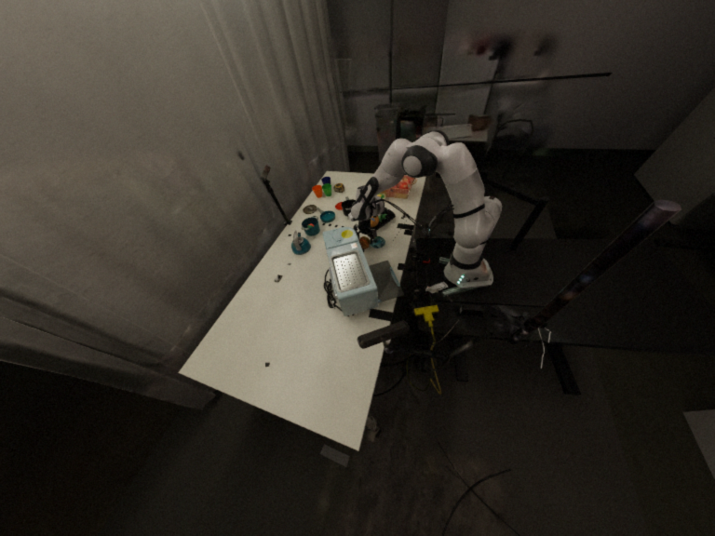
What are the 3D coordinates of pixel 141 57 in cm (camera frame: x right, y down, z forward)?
(-92.6, -90.6, 93.4)

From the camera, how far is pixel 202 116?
1205mm

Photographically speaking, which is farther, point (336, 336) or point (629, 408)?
point (629, 408)

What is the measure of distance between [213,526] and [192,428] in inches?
22.74

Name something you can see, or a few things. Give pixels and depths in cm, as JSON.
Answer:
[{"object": "light blue breakfast station", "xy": [379, 279], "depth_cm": 117.1}, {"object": "metal tray", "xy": [343, 272], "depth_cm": 103.7}]

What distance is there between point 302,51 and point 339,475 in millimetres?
3192

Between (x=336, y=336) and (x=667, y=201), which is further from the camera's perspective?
(x=336, y=336)

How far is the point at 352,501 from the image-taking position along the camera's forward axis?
1.24 m

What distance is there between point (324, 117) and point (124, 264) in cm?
230.2

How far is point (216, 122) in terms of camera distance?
128.4 centimetres

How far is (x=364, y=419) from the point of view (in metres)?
0.84

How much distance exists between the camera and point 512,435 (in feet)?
4.36

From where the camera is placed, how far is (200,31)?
112.8 centimetres

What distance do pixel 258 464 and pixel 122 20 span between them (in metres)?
2.32

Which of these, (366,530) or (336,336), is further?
(366,530)

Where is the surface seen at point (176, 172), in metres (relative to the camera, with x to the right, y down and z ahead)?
(-0.943, -0.497, 1.132)

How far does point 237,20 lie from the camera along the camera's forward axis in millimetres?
1301

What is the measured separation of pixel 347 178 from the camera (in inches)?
75.92
